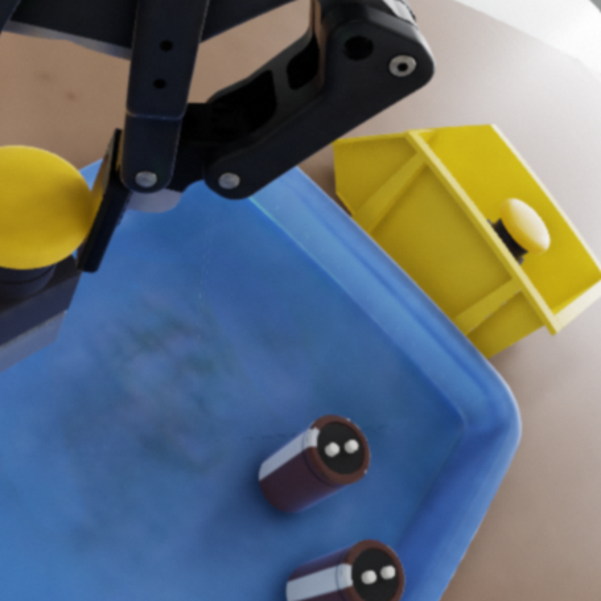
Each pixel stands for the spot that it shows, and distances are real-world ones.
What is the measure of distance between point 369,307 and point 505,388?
9.4 centimetres

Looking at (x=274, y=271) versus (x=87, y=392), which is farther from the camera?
(x=274, y=271)

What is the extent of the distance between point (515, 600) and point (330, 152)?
31.6cm

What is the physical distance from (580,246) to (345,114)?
12.63 inches

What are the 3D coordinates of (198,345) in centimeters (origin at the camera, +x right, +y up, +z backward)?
(-4.8, -2.1, -29.1)

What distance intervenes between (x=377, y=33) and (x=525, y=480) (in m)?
0.320

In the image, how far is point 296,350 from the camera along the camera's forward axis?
318mm

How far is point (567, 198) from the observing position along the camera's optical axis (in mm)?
613

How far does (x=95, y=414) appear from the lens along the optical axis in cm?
24.7

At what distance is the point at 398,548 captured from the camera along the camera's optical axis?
281mm

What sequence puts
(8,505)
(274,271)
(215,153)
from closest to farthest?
1. (215,153)
2. (8,505)
3. (274,271)

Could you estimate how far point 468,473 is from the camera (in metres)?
0.313

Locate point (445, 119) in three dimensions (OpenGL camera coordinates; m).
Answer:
(0.135, 0.173, -0.560)

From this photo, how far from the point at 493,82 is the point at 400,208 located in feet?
1.334

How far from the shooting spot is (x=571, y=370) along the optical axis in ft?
1.467

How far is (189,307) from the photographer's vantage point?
0.300 metres

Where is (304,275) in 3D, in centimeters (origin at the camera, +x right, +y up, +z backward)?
(0.2, 1.4, -35.0)

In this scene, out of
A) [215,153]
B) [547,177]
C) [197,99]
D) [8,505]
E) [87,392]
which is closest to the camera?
[215,153]

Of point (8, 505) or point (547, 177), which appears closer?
point (8, 505)

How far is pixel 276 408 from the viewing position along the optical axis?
11.52 inches

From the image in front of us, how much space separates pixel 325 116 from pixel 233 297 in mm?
196

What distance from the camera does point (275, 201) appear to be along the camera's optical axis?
362mm

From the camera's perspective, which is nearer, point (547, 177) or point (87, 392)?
point (87, 392)
